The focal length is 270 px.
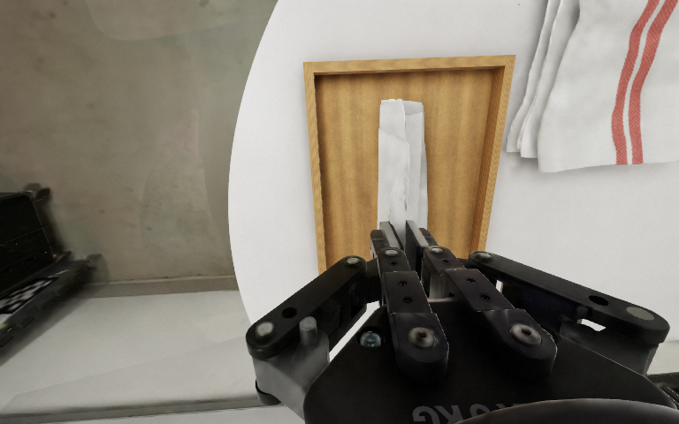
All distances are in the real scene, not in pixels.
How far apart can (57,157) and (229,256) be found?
2.228 ft

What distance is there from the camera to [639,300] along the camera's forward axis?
1.190 ft

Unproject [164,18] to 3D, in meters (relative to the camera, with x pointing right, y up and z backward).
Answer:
(-0.538, 0.598, -0.847)

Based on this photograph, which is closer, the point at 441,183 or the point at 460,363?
the point at 460,363

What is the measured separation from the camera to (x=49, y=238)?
1.073 meters

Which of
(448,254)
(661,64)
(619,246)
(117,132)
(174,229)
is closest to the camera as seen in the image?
(448,254)

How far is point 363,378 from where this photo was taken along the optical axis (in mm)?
68

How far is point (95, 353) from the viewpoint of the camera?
80.0 centimetres

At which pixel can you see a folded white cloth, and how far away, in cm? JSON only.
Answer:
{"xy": [401, 129], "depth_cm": 16.2}

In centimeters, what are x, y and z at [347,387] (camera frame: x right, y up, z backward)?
(0.2, -4.2, -6.6)

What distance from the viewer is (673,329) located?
0.383m

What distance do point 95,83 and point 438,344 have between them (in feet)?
4.118

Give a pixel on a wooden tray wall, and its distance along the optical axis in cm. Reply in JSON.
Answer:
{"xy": [431, 61], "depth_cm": 23.1}

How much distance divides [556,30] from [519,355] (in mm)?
285

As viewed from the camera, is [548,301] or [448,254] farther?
[448,254]

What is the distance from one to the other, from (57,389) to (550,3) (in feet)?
3.887

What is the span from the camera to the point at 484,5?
0.241m

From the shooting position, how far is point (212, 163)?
3.293ft

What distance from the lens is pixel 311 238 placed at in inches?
12.12
